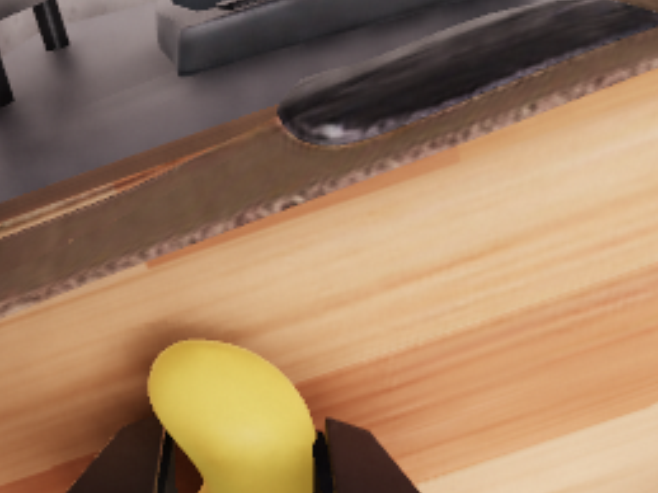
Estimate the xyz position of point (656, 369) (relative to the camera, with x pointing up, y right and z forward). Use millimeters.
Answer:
(-23, 59, 145)

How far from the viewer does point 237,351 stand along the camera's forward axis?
0.363ft

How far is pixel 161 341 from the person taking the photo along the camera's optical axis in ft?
0.39

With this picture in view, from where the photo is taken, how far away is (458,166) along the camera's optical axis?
120mm

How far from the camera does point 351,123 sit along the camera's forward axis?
0.328ft

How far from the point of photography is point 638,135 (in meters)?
0.12

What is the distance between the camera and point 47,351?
11.5cm

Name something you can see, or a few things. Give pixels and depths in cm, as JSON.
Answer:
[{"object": "yellow banana", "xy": [252, 445], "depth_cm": 10.4}]

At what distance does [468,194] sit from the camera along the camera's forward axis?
122 mm

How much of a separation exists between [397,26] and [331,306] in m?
0.11

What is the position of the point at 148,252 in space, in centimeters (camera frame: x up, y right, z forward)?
(-0.1, -2.3, 8.9)

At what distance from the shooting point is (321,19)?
0.21 metres
